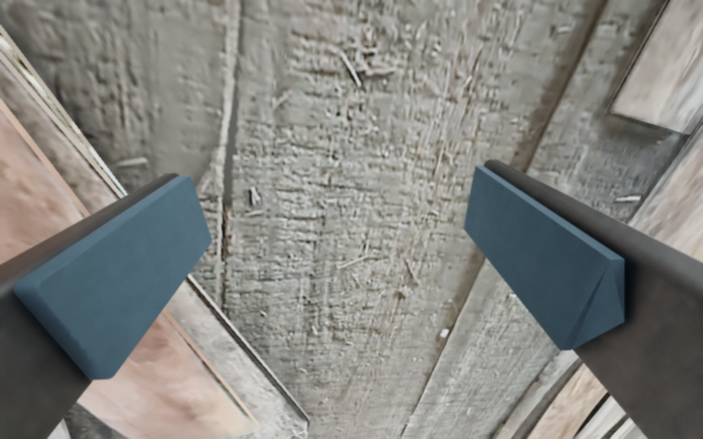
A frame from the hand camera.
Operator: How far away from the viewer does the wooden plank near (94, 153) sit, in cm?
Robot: approximately 12.4 centimeters
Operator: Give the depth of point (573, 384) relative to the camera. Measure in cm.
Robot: approximately 32.1 centimeters
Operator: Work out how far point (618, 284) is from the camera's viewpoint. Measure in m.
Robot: approximately 0.038 meters
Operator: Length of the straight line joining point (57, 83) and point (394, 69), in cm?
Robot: approximately 16.0 centimeters
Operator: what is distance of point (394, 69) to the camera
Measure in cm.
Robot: approximately 15.3 centimeters
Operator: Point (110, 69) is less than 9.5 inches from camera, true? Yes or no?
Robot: yes
